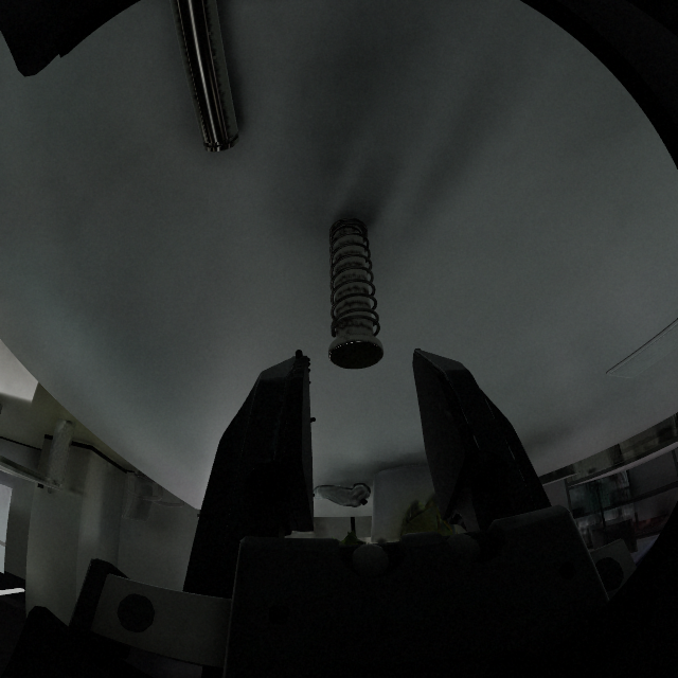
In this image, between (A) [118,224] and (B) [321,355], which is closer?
(A) [118,224]

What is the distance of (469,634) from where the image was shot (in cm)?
1.8

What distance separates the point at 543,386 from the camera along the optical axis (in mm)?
283

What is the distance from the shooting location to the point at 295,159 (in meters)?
0.107

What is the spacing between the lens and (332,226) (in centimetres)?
13.1

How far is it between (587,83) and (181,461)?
2.046 feet

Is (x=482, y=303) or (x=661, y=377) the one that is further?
(x=661, y=377)

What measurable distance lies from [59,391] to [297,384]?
1.141 ft

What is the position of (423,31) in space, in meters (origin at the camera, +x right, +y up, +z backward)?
(0.024, 0.089, -0.068)

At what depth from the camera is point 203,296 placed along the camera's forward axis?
0.543 ft

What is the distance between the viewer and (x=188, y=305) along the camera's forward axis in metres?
0.171

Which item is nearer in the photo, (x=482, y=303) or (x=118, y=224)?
(x=118, y=224)

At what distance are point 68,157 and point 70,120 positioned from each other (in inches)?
0.66

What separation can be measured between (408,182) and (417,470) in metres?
0.498

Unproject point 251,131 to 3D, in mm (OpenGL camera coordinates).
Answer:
(-29, 69, -96)

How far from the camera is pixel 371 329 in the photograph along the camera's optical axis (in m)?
0.105

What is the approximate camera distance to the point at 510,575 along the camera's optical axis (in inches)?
0.88
